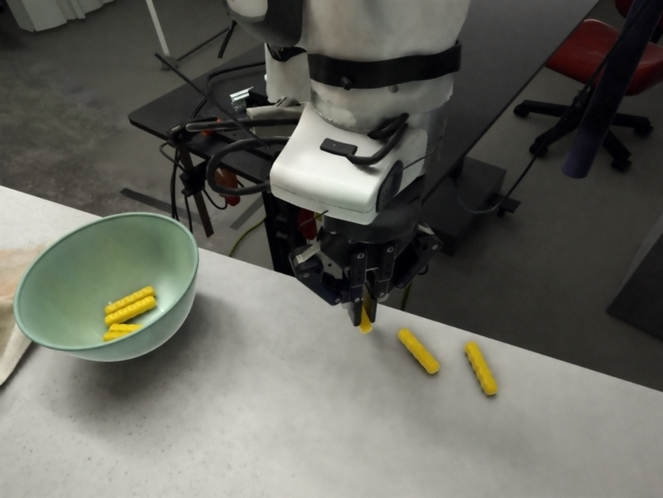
Input: distance camera the green bowl at (142, 244)
Output: about 48.7 centimetres
Input: Is it more than 90 centimetres from the camera to the spot at (560, 218)? (Y/N)
Output: Y
Input: From this vantage point, how far off is the spot at (628, 371)?
Output: about 132.9 centimetres
